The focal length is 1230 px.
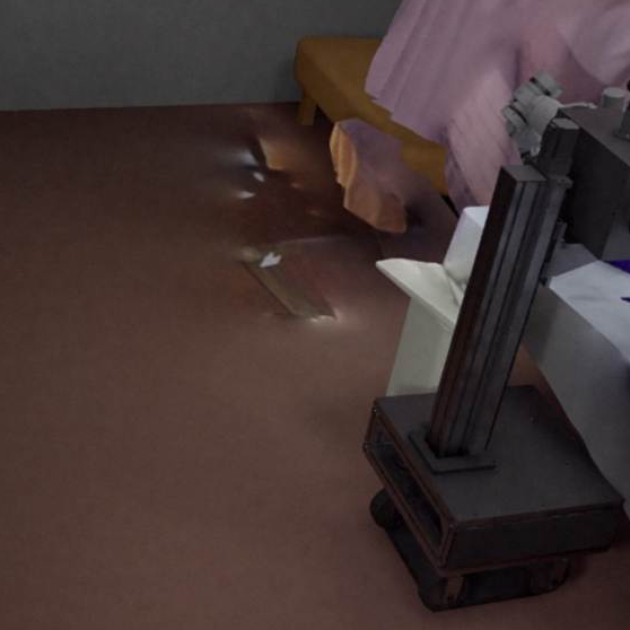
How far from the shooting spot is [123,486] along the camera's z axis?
352.6cm

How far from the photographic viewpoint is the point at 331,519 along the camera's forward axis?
3563mm

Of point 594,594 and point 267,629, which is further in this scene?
point 594,594

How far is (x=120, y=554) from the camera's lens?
329.0cm

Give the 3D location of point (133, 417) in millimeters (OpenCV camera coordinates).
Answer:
(-559, 315, 3806)

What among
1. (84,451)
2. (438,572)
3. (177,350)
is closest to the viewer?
(438,572)

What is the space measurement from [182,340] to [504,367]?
58.96 inches

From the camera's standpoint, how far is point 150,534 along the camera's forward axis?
3.377m

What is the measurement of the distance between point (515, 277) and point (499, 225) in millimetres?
148

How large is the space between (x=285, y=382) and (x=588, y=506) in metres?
1.278

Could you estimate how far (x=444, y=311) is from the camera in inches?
139.93

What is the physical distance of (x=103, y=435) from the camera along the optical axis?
370.5cm

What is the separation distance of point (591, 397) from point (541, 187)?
29.05 inches

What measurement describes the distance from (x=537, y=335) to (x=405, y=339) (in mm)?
483

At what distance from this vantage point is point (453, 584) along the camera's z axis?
126.67 inches

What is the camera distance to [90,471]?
3555 mm

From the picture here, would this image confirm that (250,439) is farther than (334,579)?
Yes

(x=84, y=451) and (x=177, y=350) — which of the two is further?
(x=177, y=350)

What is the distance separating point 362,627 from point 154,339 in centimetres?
138.7

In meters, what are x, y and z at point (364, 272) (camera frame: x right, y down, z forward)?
(0.193, -0.167, 4.854)

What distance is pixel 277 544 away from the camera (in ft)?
11.263

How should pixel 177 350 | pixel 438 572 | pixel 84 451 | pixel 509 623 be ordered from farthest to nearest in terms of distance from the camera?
pixel 177 350, pixel 84 451, pixel 509 623, pixel 438 572

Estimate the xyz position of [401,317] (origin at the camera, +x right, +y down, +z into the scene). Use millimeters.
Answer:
(323, 11, 4609)
